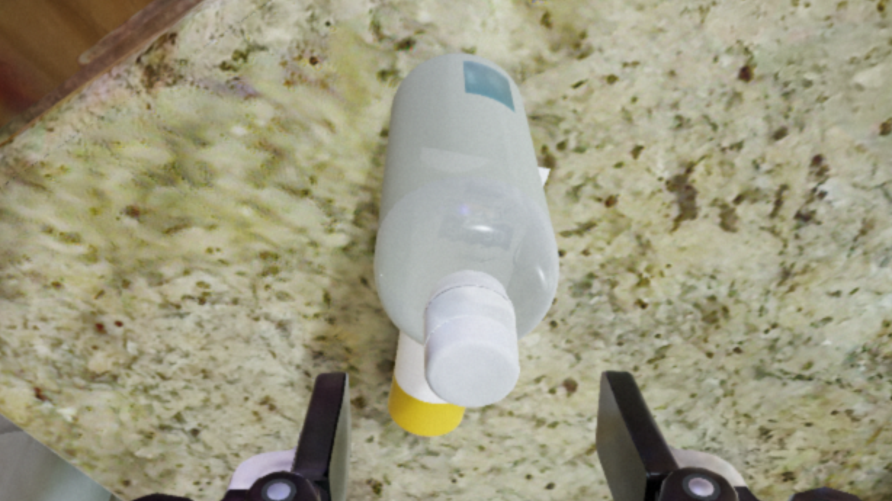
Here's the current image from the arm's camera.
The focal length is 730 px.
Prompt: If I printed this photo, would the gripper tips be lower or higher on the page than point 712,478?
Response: higher

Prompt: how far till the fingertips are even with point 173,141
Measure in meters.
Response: around 0.177 m

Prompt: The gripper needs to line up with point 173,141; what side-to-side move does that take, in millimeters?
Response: 127 mm left

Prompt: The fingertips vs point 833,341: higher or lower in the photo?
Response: lower

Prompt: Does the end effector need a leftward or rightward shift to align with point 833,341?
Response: right

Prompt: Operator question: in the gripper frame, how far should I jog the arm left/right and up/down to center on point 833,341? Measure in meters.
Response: 0.213 m right, 0.098 m down

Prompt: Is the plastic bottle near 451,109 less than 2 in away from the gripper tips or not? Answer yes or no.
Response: no

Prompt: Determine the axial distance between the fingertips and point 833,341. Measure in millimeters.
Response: around 205 mm

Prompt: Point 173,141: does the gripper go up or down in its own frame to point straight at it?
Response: up

